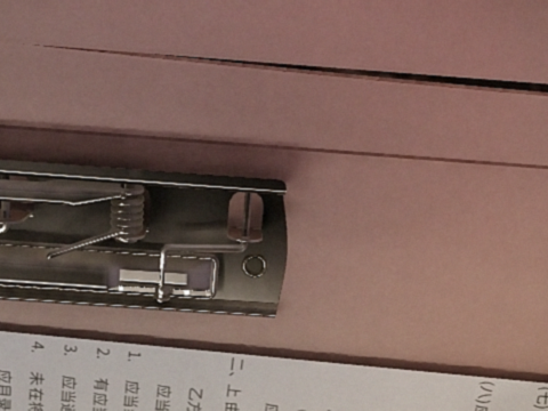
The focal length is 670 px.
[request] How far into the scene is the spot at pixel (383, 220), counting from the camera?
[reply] 5.7 in
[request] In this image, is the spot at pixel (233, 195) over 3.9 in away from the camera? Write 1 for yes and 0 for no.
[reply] 1
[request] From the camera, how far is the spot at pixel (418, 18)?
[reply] 5.2 in
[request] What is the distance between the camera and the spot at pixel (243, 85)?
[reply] 5.3 in
